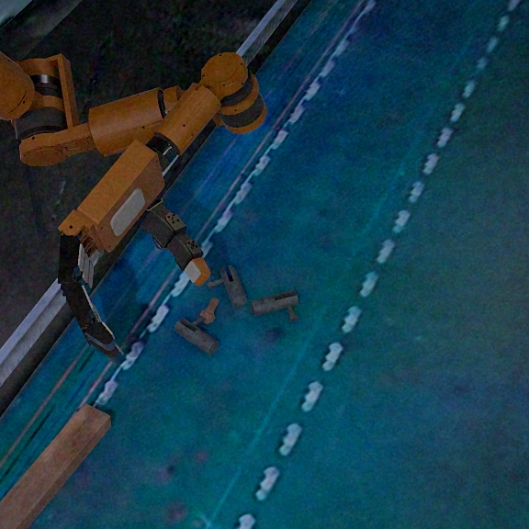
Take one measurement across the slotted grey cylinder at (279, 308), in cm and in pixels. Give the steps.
Physical size ≈ 6.5 cm
Endpoints: (254, 315), (297, 304)
Size in the image = √((297 - 254)² + (315 - 304)²) = 44 px
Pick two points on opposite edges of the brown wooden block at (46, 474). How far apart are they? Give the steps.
Physical size ≈ 4.7 cm
Endpoints: (33, 463), (61, 487)
Size in the image = √((61 - 33)² + (487 - 463)²) = 37 px
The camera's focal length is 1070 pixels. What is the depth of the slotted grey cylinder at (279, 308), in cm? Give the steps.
Distance from the camera = focal length · physical size / size in the image = 1070 · 6.5 / 44 = 158.1 cm
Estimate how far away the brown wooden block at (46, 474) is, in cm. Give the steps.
Distance from the camera = focal length · physical size / size in the image = 1070 · 4.7 / 37 = 135.9 cm
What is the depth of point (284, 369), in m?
1.458
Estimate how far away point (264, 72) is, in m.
1.965
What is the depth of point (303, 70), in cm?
195.8
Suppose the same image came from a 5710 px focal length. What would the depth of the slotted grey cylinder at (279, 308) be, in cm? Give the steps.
Distance from the camera = focal length · physical size / size in the image = 5710 · 6.5 / 44 = 843.5 cm
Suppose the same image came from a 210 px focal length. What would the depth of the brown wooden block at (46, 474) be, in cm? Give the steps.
Distance from the camera = focal length · physical size / size in the image = 210 · 4.7 / 37 = 26.7 cm
